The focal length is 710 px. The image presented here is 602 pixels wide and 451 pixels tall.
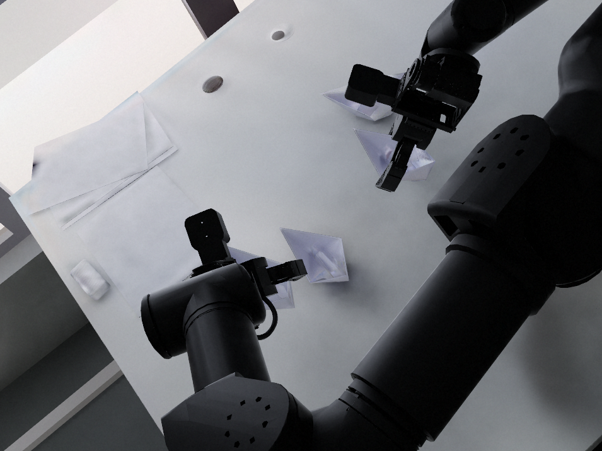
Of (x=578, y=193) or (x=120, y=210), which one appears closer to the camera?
(x=578, y=193)

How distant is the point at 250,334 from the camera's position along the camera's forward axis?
72.3 cm

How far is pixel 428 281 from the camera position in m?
0.59

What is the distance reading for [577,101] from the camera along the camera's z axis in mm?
616

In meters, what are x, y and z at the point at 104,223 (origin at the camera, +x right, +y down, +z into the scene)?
(-0.408, -0.005, 1.467)

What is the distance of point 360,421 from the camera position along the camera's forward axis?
53.9 centimetres

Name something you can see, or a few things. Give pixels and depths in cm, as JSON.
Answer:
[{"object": "small white block", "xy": [94, 281], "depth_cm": 136.0}, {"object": "pale lavender paper boat", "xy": [323, 264], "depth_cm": 119.7}]

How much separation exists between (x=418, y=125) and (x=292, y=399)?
60.1 centimetres

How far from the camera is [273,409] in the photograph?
542 mm

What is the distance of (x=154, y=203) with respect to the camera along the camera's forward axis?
4.753 ft

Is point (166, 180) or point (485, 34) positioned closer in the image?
point (485, 34)

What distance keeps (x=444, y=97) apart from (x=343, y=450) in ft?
1.97

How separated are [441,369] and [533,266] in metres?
0.11

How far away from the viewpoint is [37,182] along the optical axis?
1604 millimetres

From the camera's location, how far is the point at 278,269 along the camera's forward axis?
1015mm

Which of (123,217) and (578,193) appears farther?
(123,217)

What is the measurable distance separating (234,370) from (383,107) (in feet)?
2.62

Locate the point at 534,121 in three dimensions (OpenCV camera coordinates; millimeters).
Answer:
(193, -86, 589)
